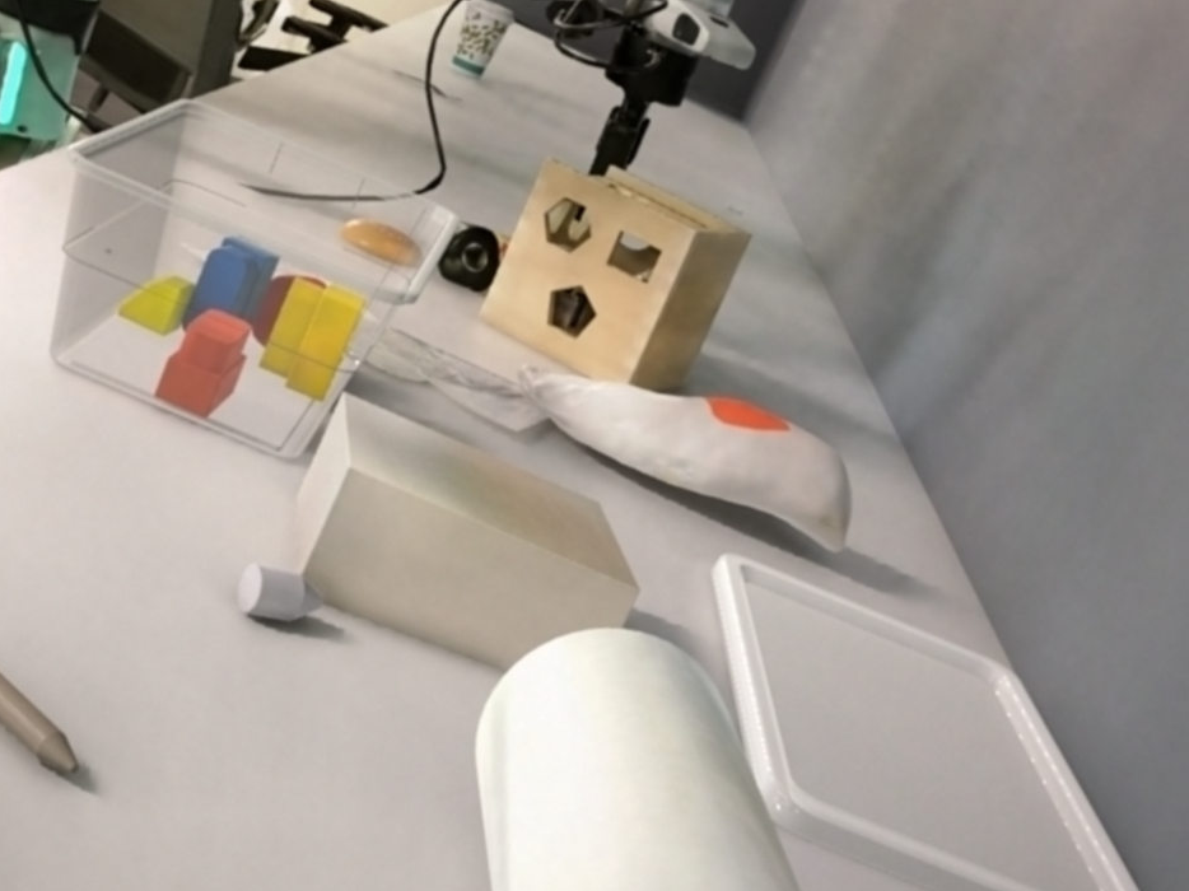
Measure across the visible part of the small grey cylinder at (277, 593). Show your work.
Actual span ≈ 3.8 cm
Edges: (239, 586), (323, 602)
Span in pixels = √((323 - 239)² + (602 - 586)²) = 86 px
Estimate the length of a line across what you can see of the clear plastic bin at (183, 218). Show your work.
Actual span ≈ 17.7 cm
Edges: (68, 207), (377, 339)
Span in pixels = √((377 - 68)² + (339 - 207)²) = 336 px
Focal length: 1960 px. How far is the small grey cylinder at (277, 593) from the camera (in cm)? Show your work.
Distance = focal length × actual span / span in pixels = 1960 × 3.8 / 86 = 86.6 cm
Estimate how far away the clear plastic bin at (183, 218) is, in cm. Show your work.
Distance = focal length × actual span / span in pixels = 1960 × 17.7 / 336 = 103.2 cm
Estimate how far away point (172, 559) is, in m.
0.879
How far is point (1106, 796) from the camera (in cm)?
103.1
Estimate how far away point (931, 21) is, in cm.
264.1
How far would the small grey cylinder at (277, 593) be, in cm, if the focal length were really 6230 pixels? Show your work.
Distance = focal length × actual span / span in pixels = 6230 × 3.8 / 86 = 275.3 cm
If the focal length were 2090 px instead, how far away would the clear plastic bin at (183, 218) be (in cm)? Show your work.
Distance = focal length × actual span / span in pixels = 2090 × 17.7 / 336 = 110.1 cm
